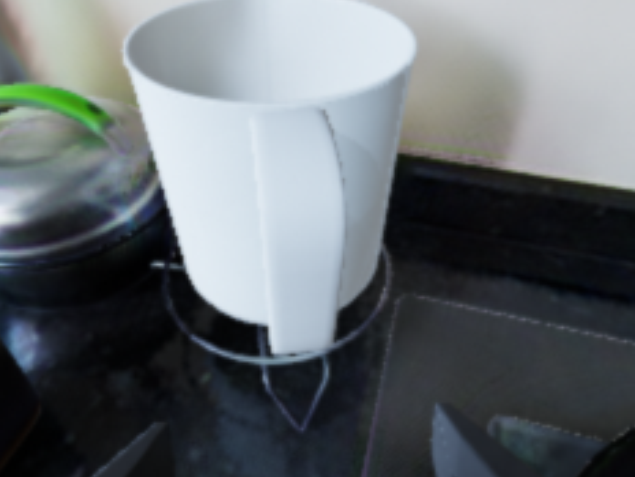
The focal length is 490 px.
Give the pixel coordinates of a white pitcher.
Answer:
(286, 206)

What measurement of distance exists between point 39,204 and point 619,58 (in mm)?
330

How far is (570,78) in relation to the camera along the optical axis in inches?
11.37

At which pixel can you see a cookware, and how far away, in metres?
(26,201), 0.260 metres

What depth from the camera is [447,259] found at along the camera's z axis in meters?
0.346

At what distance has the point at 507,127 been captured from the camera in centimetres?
32.0

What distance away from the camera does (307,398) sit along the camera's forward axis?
26.9 centimetres

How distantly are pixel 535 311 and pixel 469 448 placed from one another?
25.3cm

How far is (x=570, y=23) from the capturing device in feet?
0.884

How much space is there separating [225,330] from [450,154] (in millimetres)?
193

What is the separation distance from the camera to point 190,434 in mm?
255

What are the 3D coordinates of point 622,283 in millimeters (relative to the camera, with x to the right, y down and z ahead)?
(204, 29, 332)

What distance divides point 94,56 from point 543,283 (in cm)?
36.4

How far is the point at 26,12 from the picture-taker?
1.176ft

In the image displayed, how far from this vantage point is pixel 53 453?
0.810 ft

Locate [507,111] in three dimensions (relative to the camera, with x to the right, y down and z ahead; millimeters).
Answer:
(122, -82, 312)
